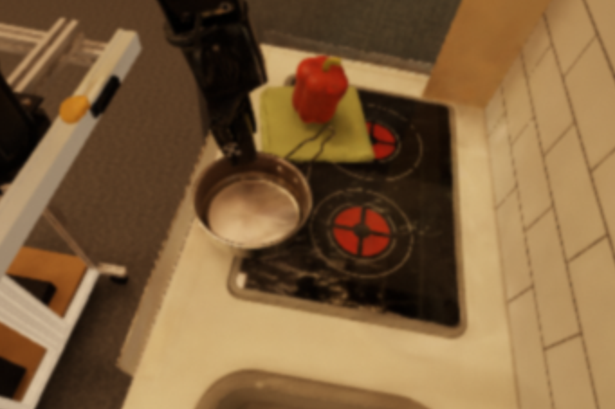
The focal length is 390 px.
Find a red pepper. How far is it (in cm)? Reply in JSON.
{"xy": [318, 76], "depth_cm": 35.5}
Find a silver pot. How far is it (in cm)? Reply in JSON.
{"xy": [264, 190], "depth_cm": 35.9}
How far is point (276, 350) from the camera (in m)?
0.292
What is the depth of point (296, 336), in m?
0.299
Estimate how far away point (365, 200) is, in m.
0.365
